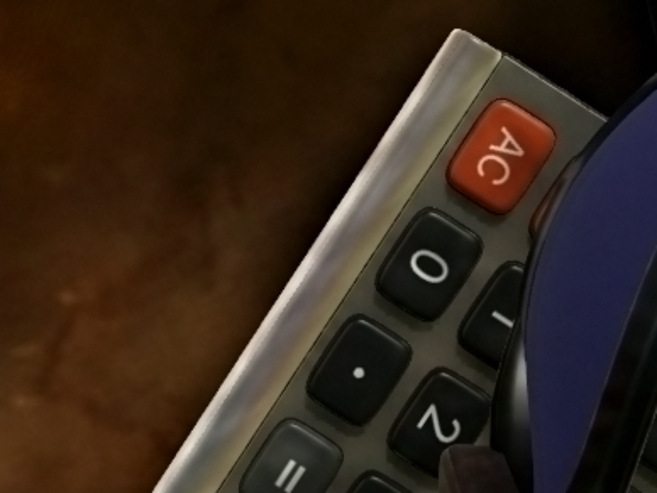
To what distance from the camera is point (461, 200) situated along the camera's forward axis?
0.205 metres

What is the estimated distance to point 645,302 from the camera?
0.132 m

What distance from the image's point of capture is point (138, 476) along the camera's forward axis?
0.220 metres

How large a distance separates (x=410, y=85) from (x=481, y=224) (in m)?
0.024

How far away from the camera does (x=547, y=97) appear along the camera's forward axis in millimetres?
203

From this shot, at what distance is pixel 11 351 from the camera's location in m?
0.203

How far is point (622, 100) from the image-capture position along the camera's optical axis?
0.220 m

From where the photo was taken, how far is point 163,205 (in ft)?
0.685

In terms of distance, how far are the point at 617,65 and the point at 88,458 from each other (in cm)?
9.9

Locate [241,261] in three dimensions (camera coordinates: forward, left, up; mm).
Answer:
(218, 13, -2)

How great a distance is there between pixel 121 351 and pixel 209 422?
0.017 meters

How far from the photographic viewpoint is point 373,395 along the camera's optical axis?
20.7 cm

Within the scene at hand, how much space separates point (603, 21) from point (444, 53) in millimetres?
28

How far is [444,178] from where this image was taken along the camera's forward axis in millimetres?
205

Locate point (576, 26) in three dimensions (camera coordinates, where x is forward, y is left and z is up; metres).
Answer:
(0.216, -0.037, 0.033)

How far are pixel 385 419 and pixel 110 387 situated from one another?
0.041 metres

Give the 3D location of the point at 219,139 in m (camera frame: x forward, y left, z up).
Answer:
(0.208, 0.016, 0.015)
